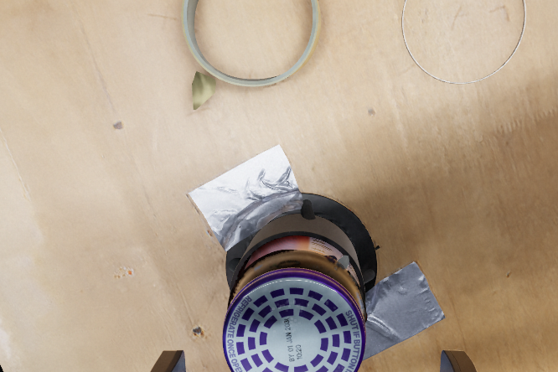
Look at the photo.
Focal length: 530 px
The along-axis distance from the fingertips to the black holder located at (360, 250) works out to 179 mm.
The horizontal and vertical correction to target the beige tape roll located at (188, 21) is 76 mm left and 146 mm up.
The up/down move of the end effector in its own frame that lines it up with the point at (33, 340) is 69 mm down.
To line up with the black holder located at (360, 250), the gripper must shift right.
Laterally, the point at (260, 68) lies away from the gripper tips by 35 mm left.
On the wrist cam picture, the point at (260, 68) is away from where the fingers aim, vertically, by 122 mm up.
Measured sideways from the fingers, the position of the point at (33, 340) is 205 mm left.
